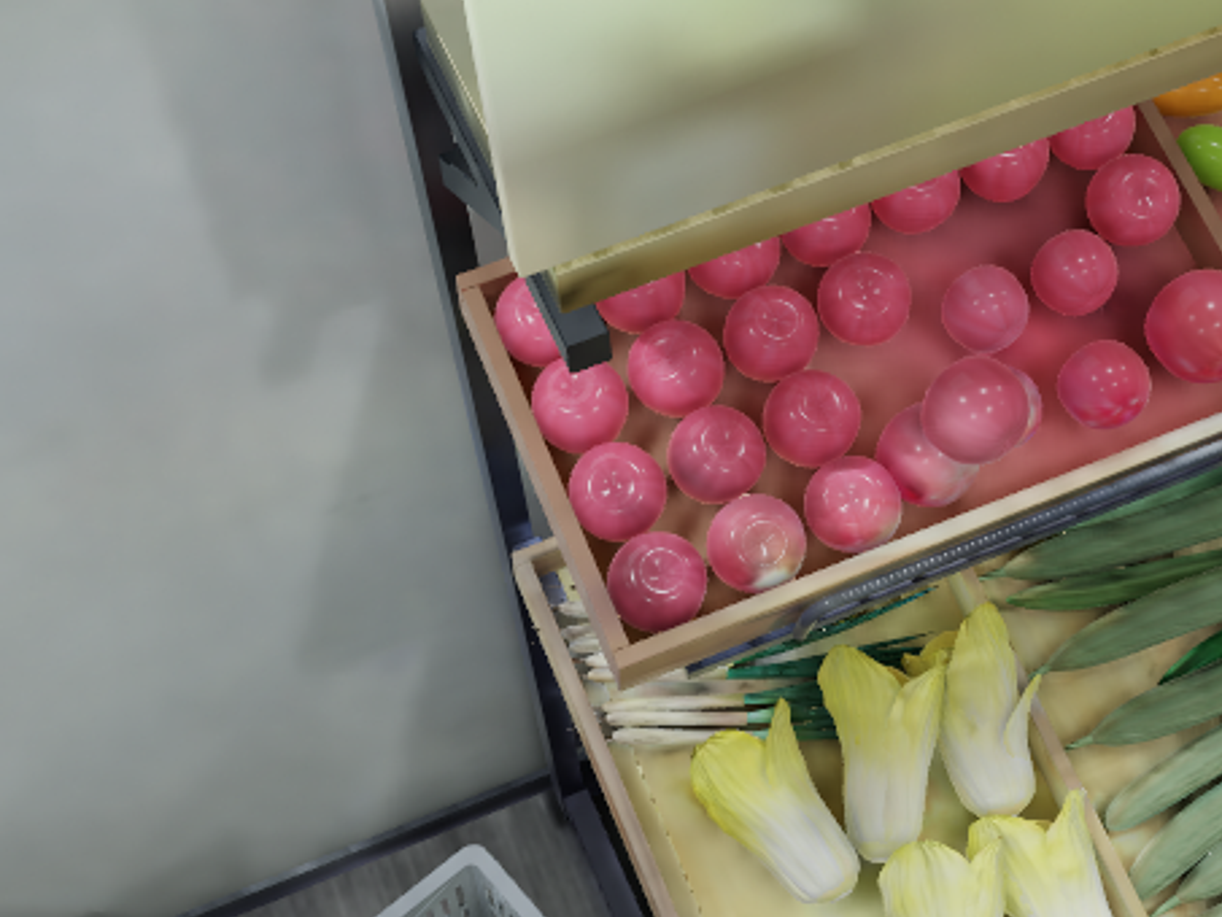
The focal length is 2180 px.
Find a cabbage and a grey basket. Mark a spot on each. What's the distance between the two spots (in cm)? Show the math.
Cabbage: at (737, 764), depth ≈ 197.7 cm
Grey basket: at (422, 899), depth ≈ 185.2 cm
Gap in the image plane ≈ 28.3 cm
Depth gap = 197.7 - 185.2 = 12.5 cm
Straight-line distance = √(gap in the image plane² + depth gap²) = √(28.3² + 12.5²) = 30.9 cm
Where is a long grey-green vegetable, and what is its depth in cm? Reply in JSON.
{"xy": [1145, 713], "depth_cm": 207.6}
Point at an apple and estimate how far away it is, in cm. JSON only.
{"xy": [1204, 314], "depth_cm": 171.5}
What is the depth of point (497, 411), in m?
1.969
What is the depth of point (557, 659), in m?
2.056
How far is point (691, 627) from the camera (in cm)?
162.9
